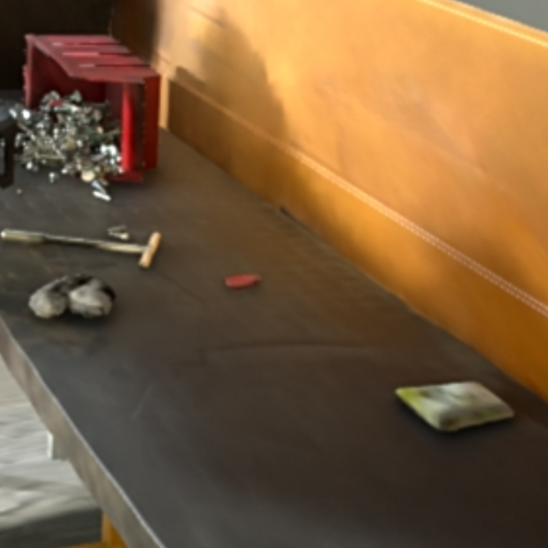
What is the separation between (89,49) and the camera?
78.52 inches

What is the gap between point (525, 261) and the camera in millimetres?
1387

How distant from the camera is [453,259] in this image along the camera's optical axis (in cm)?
148.1

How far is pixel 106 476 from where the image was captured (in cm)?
118.4

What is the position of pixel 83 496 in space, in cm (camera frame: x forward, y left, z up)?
(312.0, 40.2, -46.8)

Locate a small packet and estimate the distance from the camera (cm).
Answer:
(445, 413), 130.0 cm

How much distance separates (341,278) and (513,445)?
0.383m

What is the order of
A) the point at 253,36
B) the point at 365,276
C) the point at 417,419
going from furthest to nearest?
the point at 253,36
the point at 365,276
the point at 417,419

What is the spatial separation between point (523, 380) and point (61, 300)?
1.477ft

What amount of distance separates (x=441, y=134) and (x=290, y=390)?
32.2cm

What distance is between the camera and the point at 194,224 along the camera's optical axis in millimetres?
1746

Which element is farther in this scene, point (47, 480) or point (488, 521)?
point (47, 480)

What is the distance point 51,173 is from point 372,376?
0.667m

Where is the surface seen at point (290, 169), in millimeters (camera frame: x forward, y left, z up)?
(1777, -20, 126)

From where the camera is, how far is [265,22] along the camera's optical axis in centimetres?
181.5

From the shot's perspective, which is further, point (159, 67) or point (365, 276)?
point (159, 67)

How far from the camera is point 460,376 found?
4.605ft

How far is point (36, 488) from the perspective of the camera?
10.278 feet
